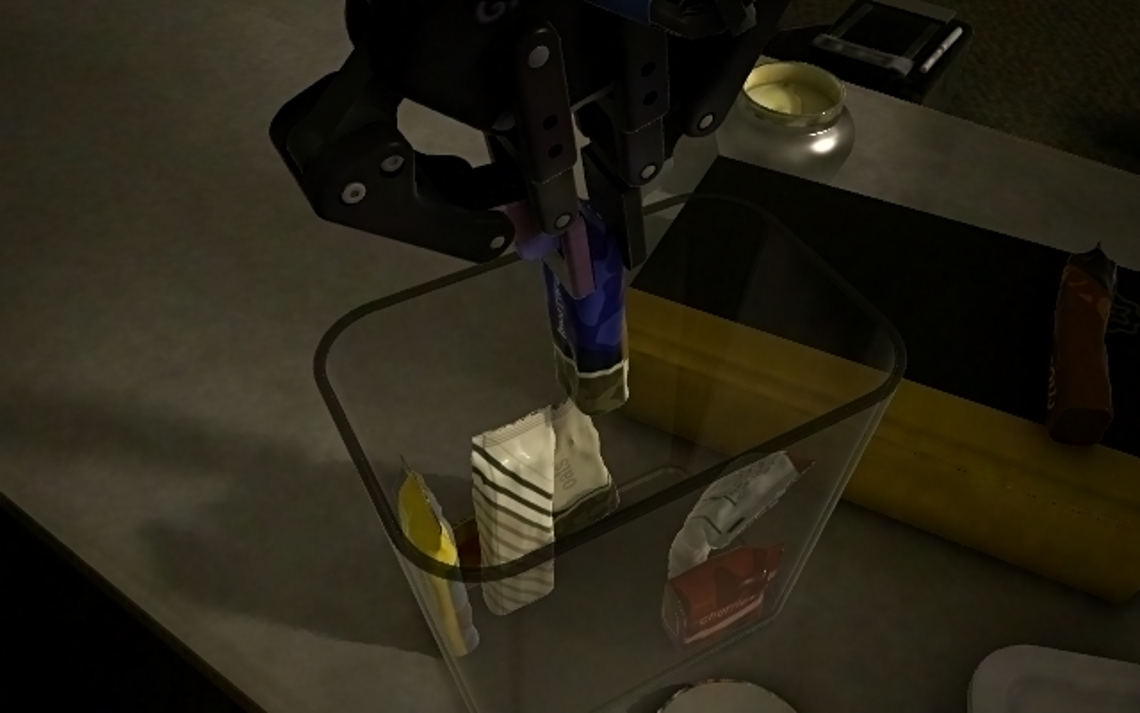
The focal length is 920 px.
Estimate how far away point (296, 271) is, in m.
0.520
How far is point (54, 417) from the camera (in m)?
0.448
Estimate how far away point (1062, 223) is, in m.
0.550
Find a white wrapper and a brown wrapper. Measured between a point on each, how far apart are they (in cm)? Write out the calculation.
White wrapper: pixel (503, 533), depth ≈ 33.8 cm
Brown wrapper: pixel (1087, 384), depth ≈ 36.2 cm
Difference in the image plane ≈ 23.4 cm
Depth difference = 36.2 - 33.8 = 2.4 cm
Total distance = √(difference in the image plane² + depth difference²) = √(23.4² + 2.4²) = 23.5 cm
